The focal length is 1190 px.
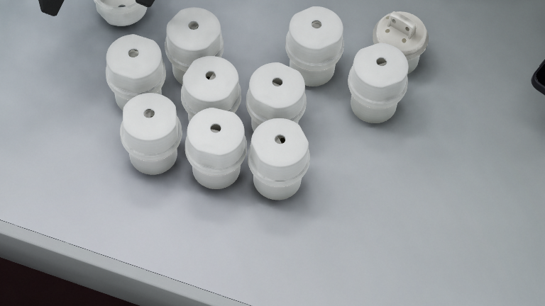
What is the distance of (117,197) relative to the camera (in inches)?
38.61

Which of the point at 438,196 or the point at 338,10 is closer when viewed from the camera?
the point at 438,196

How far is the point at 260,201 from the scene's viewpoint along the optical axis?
3.226 feet

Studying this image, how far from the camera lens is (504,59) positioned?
3.502ft

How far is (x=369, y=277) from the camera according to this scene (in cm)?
95.1

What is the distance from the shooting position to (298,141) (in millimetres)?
940

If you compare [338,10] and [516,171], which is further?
[338,10]

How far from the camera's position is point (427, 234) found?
973 mm

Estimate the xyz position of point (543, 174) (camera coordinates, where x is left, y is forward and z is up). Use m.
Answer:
(-0.230, 1.006, -0.018)

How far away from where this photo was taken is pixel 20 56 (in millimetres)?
1052

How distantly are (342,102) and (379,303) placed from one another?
7.57 inches

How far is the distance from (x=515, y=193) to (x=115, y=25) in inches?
15.05

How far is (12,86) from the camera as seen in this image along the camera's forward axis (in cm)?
103.5

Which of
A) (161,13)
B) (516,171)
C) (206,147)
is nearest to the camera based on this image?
(206,147)

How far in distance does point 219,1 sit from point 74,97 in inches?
6.48

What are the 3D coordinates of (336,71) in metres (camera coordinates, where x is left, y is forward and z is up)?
(-0.056, 1.054, 0.073)

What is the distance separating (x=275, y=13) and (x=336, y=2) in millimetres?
58
